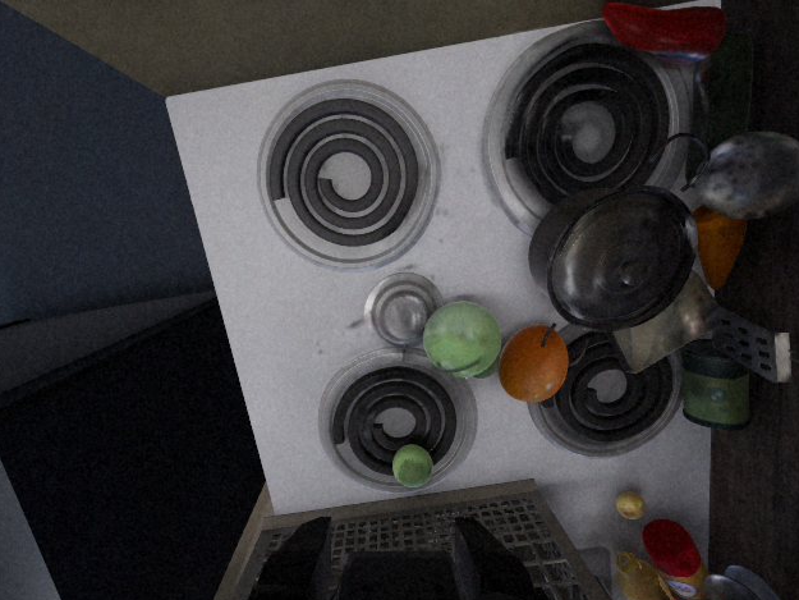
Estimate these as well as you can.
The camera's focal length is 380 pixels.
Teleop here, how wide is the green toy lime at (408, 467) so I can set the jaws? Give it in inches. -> About 1.1 in.
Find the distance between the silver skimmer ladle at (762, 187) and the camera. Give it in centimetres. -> About 21.5 cm.
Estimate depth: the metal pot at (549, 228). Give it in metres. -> About 0.246 m.
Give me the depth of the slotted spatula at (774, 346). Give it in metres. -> About 0.217 m.
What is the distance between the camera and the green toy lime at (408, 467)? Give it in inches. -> About 10.6 in.
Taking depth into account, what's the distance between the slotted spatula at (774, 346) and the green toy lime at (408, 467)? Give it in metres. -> About 0.232 m.
